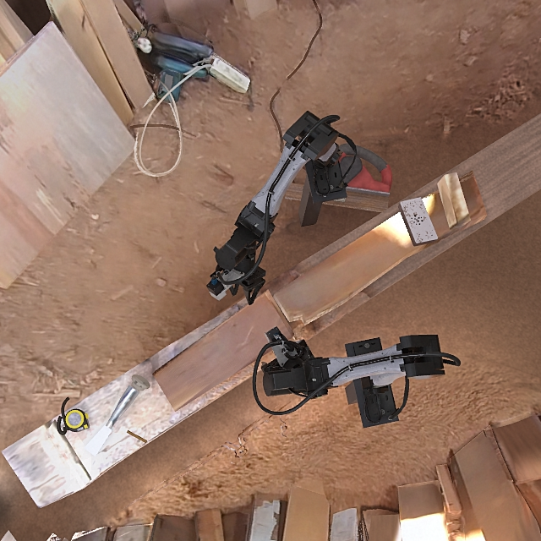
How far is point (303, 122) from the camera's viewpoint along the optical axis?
6.968 ft

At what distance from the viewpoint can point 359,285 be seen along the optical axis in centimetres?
245.7

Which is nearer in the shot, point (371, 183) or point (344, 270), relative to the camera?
point (344, 270)

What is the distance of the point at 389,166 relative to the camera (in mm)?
3061

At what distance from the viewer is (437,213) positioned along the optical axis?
2.508 meters

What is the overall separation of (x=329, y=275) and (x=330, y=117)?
52.9cm

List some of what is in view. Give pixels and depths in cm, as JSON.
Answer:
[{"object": "short reddish-brown board", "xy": [191, 373], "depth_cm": 238.9}, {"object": "orange brown plank", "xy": [313, 289], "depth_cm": 245.1}, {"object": "white power strip", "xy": [217, 66], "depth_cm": 310.6}, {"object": "white speckled block", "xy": [423, 232], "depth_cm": 245.8}, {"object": "black yellow tape measure", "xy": [75, 423], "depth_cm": 234.3}, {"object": "small wooden offcut block", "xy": [462, 216], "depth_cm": 240.6}]

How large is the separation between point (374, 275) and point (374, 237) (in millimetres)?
108

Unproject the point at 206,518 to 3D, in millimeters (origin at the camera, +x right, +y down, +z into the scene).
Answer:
(-187, 726, 2696)

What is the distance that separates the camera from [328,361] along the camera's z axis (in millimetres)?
2068

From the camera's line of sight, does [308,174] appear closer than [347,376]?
No

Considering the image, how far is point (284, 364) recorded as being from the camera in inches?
87.59

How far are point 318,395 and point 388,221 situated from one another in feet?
2.052

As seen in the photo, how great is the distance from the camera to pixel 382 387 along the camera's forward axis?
2.325m

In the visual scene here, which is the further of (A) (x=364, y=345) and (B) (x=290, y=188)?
(B) (x=290, y=188)

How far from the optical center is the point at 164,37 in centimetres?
310.0

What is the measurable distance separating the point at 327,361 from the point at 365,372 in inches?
3.63

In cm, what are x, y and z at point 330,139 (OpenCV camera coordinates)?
(13.7, -30.3, 212.0)
